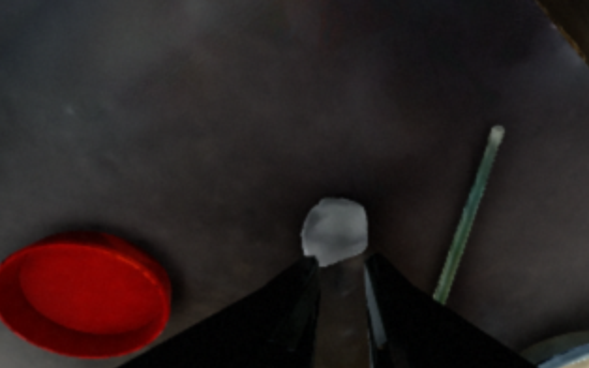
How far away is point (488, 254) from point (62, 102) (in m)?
0.152

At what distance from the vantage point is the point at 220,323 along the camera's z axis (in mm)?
67

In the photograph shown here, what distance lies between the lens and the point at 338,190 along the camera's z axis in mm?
120

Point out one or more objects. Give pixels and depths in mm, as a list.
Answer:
- red saucer (45, 295): 140 mm
- green rod (468, 213): 118 mm

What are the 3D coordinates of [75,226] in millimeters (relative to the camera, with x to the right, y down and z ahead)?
(-68, 13, 129)

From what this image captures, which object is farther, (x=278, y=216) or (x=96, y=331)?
(x=96, y=331)

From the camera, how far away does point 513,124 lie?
0.347 ft

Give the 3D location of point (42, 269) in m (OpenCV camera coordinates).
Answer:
(-0.080, 0.028, 0.134)

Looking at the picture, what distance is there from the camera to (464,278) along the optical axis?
5.42 inches

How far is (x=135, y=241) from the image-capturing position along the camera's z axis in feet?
0.432

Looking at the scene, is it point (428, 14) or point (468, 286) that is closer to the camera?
point (428, 14)

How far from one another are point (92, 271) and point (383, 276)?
0.333 feet

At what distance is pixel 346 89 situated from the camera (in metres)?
0.103

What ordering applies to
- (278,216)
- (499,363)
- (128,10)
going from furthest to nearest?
(278,216) → (128,10) → (499,363)

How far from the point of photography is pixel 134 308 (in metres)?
0.143

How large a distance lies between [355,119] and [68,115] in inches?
3.20

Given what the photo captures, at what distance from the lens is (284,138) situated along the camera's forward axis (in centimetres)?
11.2
